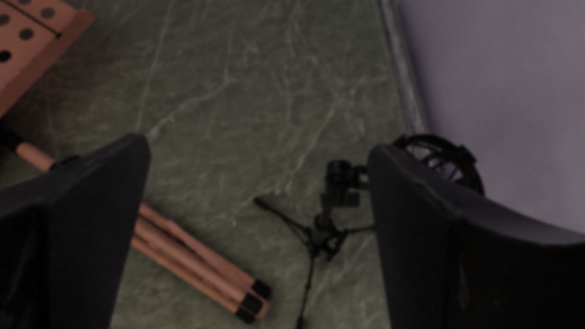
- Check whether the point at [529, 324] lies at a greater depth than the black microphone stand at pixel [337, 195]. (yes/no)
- no
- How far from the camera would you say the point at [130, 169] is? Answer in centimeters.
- approx. 13 cm
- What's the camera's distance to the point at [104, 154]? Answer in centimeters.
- approx. 12 cm
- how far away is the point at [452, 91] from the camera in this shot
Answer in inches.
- approx. 27 in
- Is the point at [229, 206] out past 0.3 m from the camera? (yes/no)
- yes
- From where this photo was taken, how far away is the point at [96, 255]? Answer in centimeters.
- approx. 11 cm
